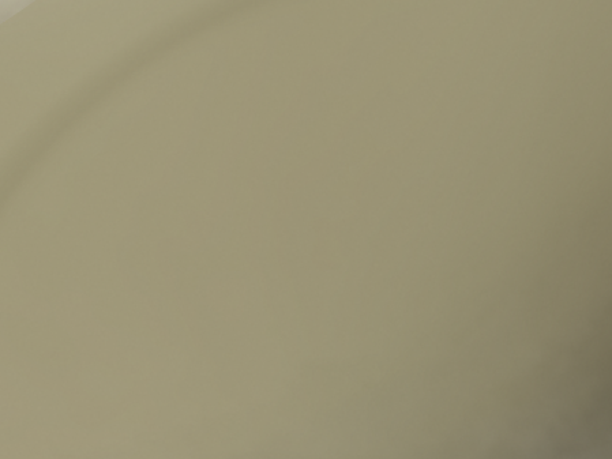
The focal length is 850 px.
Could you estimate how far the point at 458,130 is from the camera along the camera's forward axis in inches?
1.38

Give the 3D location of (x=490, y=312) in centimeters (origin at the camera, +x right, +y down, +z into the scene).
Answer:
(0.7, 0.3, 3.1)

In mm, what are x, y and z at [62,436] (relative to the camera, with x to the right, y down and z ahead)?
(-8, 7, 29)

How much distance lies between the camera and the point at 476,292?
3.1cm

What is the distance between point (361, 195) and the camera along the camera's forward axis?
0.110 ft

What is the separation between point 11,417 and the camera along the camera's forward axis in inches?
1.15

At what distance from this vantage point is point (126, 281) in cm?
3.2

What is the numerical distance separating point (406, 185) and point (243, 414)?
0.037 feet

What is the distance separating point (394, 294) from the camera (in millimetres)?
31

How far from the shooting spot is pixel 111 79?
37 millimetres

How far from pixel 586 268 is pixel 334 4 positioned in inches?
0.66

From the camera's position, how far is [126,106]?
0.119 feet

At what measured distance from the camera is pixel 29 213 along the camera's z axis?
0.034m

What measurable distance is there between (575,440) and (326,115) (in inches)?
0.64

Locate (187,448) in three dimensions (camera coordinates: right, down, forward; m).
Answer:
(-0.004, 0.007, 0.029)
